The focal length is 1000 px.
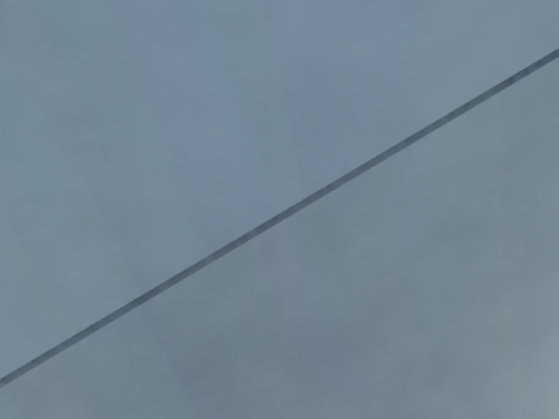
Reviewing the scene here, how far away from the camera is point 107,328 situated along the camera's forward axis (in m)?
0.202

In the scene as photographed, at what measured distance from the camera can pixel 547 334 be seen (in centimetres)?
33.5

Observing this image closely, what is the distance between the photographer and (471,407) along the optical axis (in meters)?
0.337

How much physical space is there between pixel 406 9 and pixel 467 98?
0.037 m

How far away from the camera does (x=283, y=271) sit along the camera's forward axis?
22.4 centimetres

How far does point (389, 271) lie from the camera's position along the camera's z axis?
0.249 metres

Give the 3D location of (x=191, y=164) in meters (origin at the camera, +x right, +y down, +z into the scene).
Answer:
(-0.016, -0.008, 0.186)

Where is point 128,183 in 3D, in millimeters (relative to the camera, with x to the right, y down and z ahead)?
(-26, -4, 180)

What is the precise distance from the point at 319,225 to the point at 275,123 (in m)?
0.036

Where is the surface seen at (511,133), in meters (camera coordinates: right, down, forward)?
(0.057, -0.019, 0.241)

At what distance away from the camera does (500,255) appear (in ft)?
0.914

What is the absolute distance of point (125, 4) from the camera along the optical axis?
156mm

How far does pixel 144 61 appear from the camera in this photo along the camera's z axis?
0.541 ft

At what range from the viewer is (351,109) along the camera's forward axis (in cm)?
20.1
